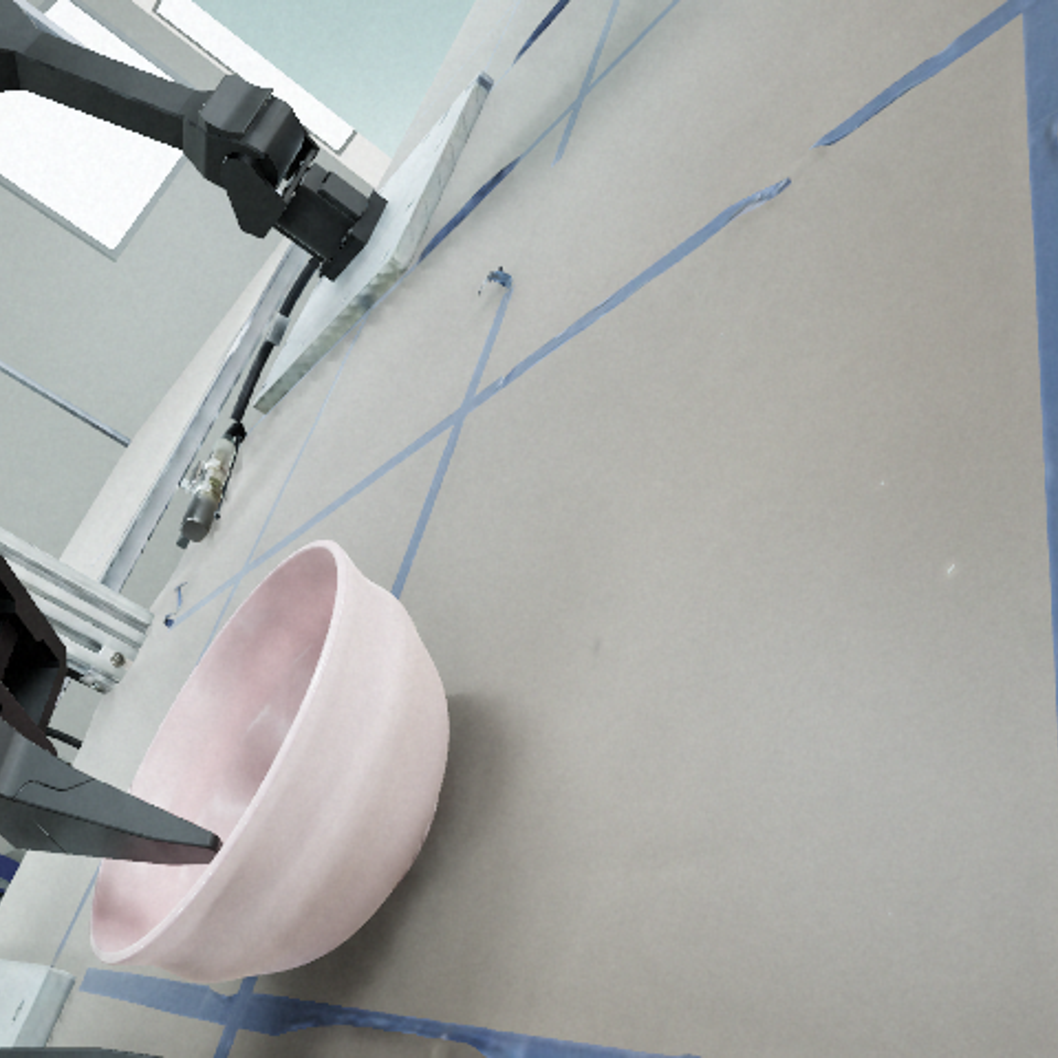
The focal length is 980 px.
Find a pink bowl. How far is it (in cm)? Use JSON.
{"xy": [336, 763], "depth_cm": 21.5}
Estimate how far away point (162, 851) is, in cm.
24.3
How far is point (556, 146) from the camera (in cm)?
53.5
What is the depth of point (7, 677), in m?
0.309
